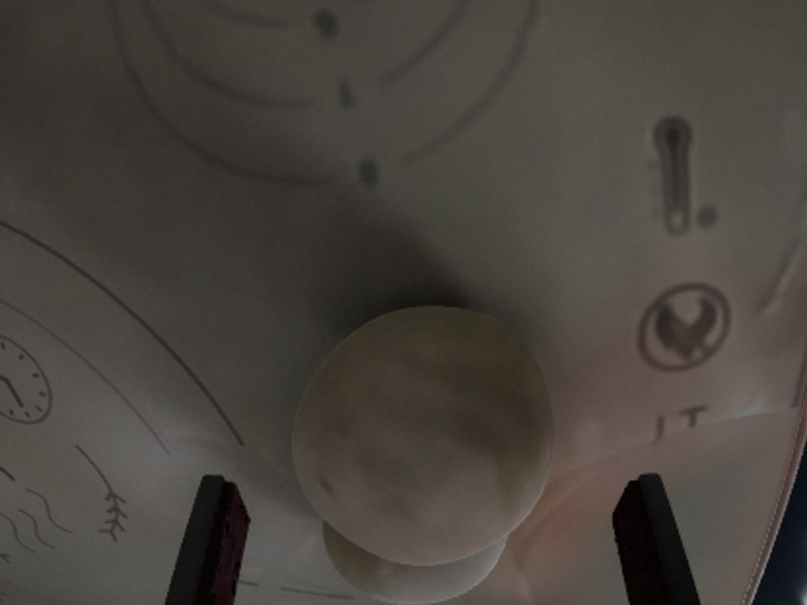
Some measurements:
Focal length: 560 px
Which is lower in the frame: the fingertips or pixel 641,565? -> Pixel 641,565 is lower in the frame.
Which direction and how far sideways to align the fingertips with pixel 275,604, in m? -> From here, 0.069 m to the left.
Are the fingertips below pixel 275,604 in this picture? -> No.
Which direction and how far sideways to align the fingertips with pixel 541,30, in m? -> From here, 0.024 m to the right.
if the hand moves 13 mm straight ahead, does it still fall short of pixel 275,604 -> Yes.
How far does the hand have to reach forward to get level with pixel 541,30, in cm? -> Estimated 6.1 cm.
